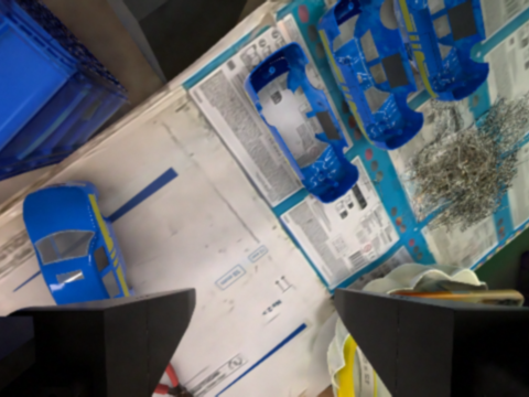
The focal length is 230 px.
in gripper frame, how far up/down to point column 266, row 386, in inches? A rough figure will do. Down 8 inches.
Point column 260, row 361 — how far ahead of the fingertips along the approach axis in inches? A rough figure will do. 6 inches.
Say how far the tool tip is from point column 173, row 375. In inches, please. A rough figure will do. 8 inches.
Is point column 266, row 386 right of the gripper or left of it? Right.
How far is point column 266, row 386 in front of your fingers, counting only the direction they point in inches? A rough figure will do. 7 inches.
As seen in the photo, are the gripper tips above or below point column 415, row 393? Above.
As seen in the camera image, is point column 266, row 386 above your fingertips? No.
